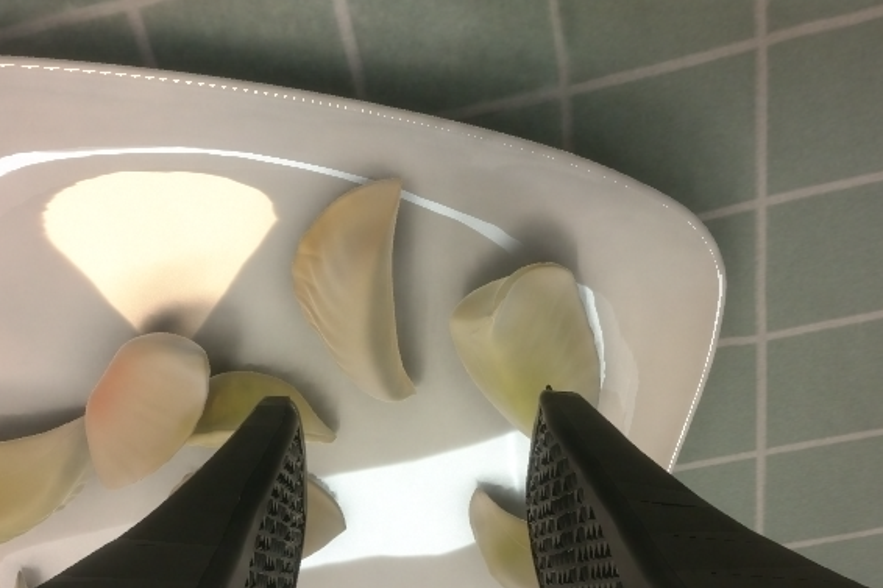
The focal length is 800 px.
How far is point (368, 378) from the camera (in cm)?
19.1
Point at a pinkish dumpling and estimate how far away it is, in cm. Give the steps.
Position in the image: (173, 387)
Endpoints: (98, 382), (186, 438)
Size in the image = √((186 − 98)² + (438 − 382)²) = 104 px
Actual size ≈ 2.7 cm
Depth = focal length × actual size ÷ size in the image = 800 × 2.7 ÷ 104 = 20.8 cm
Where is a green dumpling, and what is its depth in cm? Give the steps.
Position in the image: (549, 332)
Endpoints: (471, 376), (589, 325)
Size in the image = √((589 − 471)² + (376 − 325)²) = 129 px
Actual size ≈ 3.3 cm
Depth = focal length × actual size ÷ size in the image = 800 × 3.3 ÷ 129 = 20.5 cm
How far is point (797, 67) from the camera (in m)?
0.19
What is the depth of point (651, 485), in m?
0.09
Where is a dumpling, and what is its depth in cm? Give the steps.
Position in the image: (356, 337)
Endpoints: (344, 195), (358, 386)
Size in the image = √((358 − 344)² + (386 − 195)²) = 192 px
Actual size ≈ 4.7 cm
Depth = focal length × actual size ÷ size in the image = 800 × 4.7 ÷ 192 = 19.6 cm
